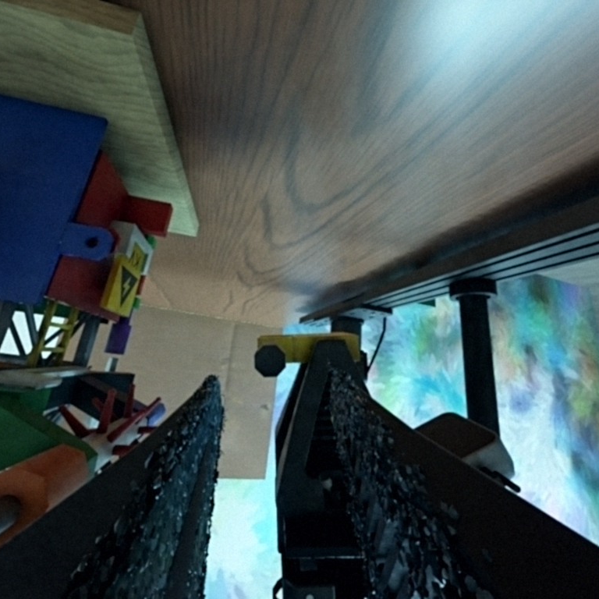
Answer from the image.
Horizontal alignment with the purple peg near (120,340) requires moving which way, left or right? left
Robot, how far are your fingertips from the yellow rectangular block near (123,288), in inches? 5.9
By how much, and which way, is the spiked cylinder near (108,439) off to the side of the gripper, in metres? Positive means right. -0.084
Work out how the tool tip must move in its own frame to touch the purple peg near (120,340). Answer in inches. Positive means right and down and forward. (-5.1, 2.1, 4.3)
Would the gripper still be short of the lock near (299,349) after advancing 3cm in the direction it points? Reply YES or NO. YES
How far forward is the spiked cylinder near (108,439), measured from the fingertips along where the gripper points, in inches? 0.7
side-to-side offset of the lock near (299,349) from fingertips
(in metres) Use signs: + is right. 0.015
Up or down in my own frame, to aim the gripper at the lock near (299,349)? down
